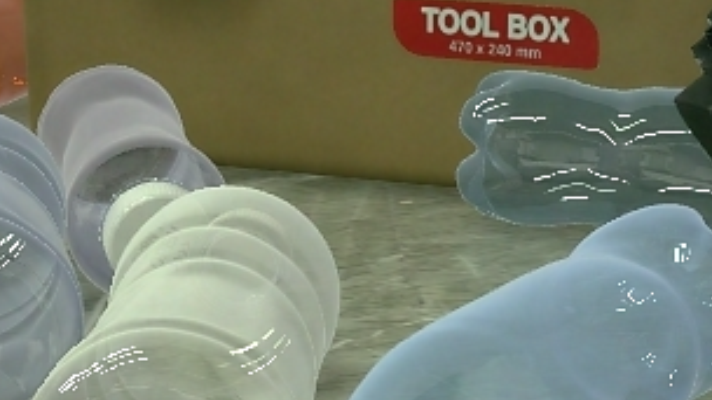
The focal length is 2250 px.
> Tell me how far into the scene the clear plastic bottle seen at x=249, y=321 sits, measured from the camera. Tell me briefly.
Maybe 53.7 centimeters.
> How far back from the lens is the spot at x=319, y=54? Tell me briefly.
Depth: 91.2 centimeters.
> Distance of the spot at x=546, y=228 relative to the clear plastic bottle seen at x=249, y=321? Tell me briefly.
34.0 centimeters
